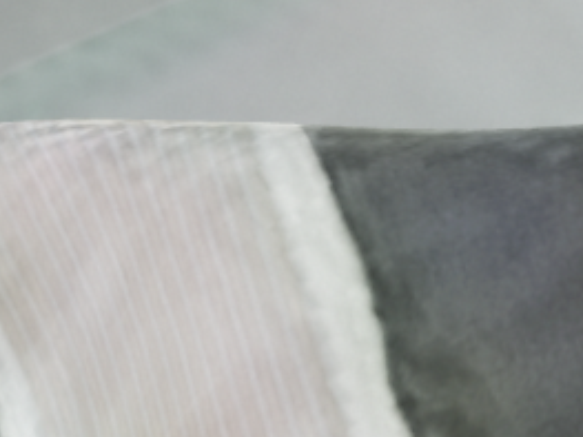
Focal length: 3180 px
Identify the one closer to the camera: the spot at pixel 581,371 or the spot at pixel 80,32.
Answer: The spot at pixel 581,371
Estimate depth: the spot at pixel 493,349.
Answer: About 61.1cm
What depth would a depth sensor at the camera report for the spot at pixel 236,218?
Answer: About 65.4cm
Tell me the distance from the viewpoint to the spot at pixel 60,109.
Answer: About 92.8cm
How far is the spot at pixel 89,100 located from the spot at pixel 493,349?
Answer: About 34.1cm
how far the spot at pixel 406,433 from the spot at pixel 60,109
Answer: About 34.0cm
